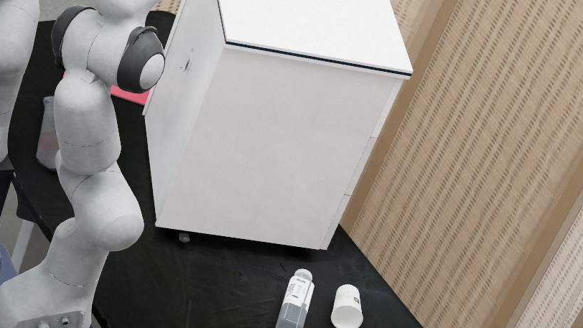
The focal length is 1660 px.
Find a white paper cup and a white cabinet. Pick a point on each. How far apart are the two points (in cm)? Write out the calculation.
White paper cup: at (347, 316), depth ≈ 354.3 cm
White cabinet: at (260, 69), depth ≈ 331.7 cm
Gap in the image plane ≈ 57.4 cm
Depth gap = 354.3 - 331.7 = 22.6 cm
Total distance = √(gap in the image plane² + depth gap²) = √(57.4² + 22.6²) = 61.7 cm
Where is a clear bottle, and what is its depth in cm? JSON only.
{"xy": [300, 283], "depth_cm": 351.0}
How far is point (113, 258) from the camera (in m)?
3.481
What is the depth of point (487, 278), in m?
4.053
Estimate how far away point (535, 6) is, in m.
3.880
